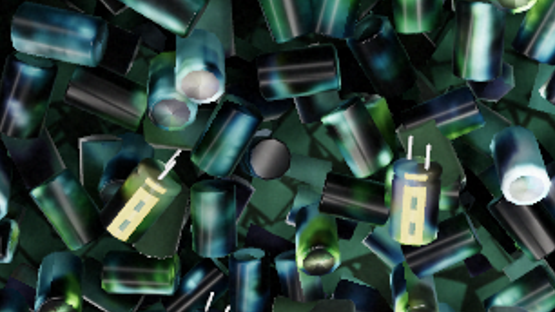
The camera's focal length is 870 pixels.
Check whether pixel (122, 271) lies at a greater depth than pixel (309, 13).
yes
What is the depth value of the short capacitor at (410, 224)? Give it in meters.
0.141 metres
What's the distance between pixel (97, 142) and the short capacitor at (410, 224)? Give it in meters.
0.061 metres
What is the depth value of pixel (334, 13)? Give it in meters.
0.138 metres
